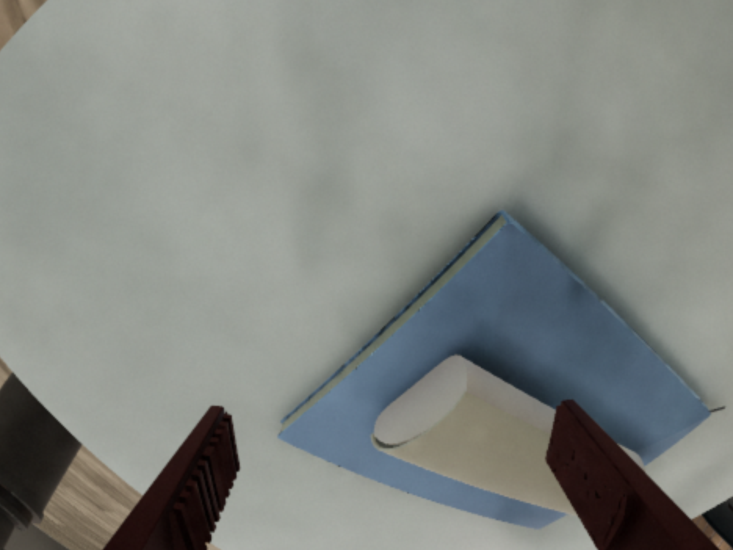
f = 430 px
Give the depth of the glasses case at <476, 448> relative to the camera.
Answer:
Its depth is about 151 mm.
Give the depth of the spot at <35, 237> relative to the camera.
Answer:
Its depth is about 153 mm.
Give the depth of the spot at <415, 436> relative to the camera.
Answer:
Its depth is about 150 mm.
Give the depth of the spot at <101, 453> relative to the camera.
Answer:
Its depth is about 246 mm.
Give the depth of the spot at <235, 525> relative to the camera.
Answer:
Its depth is about 285 mm.
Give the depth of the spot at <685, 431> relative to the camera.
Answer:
Its depth is about 205 mm.
